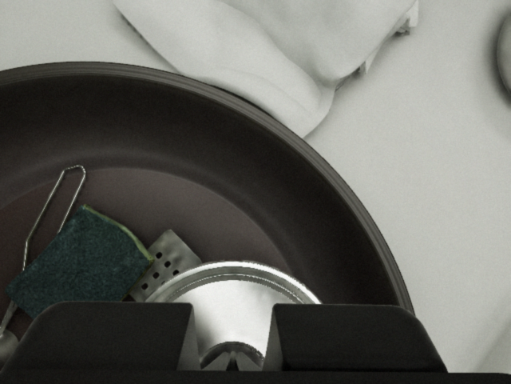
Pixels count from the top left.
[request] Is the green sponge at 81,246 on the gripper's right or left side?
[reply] Left.
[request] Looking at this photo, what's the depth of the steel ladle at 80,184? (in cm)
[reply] Roughly 23 centimetres.
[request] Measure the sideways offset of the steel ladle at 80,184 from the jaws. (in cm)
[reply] 9 centimetres left.
